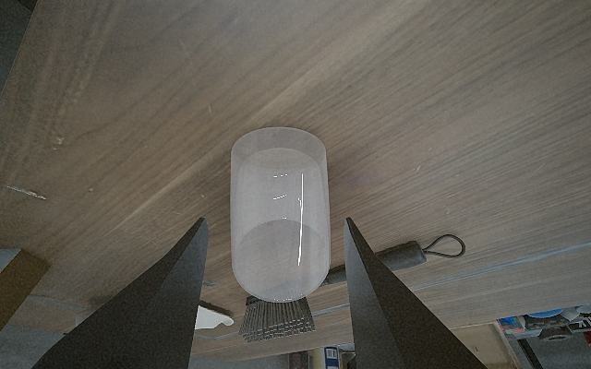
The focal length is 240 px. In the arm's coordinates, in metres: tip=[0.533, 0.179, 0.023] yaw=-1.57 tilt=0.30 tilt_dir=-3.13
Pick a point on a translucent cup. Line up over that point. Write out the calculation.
Translucent cup: pixel (294, 195)
Spot straight below the gripper: (276, 217)
Offset right in the image ≈ 0.010 m
Offset up in the image ≈ 0.013 m
Image right, in the arm's axes = (cos(yaw), sin(yaw)) = (cos(-1.57), sin(-1.57)) = (0.001, -1.000)
Image up, in the arm's axes = (-sin(yaw), cos(yaw)) = (1.000, 0.001)
Move = offset right × image right + offset up × image up = 0.010 × (0.001, -1.000) + 0.013 × (1.000, 0.001) = (0.013, -0.010) m
Goal = tip + move = (0.533, 0.179) + (0.013, -0.010) = (0.546, 0.169) m
Length of the move = √(0.013² + (-0.010)²) = 0.016 m
Lined up already (within 0.02 m)? 0.016 < 0.02, so yes
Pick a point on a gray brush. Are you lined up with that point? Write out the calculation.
Gray brush: pixel (263, 320)
Spot straight below the gripper: (276, 217)
Offset right in the image ≈ -0.036 m
Offset up in the image ≈ -0.288 m
Image right, in the arm's axes = (cos(yaw), sin(yaw)) = (cos(-1.57), sin(-1.57)) = (0.001, -1.000)
Image up, in the arm's axes = (-sin(yaw), cos(yaw)) = (1.000, 0.001)
Move = offset right × image right + offset up × image up = -0.036 × (0.001, -1.000) + (-0.288) × (1.000, 0.001) = (-0.288, 0.036) m
Goal = tip + move = (0.533, 0.179) + (-0.288, 0.036) = (0.245, 0.215) m
Length of the move = √((-0.288)² + 0.036²) = 0.290 m
Lined up (within 0.02 m)? 0.290 ≥ 0.02, so no
